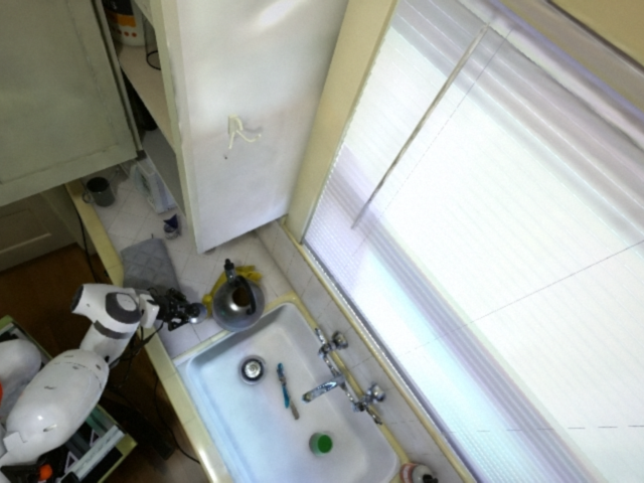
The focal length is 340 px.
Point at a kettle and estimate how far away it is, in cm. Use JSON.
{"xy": [246, 303], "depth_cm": 132.1}
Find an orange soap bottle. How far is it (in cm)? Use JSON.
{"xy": [418, 472], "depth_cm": 105.8}
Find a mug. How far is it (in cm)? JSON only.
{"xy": [109, 198], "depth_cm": 136.2}
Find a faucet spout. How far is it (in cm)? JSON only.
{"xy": [320, 388], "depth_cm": 104.8}
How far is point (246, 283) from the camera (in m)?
1.117
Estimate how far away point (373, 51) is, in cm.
61.6
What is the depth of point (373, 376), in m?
1.137
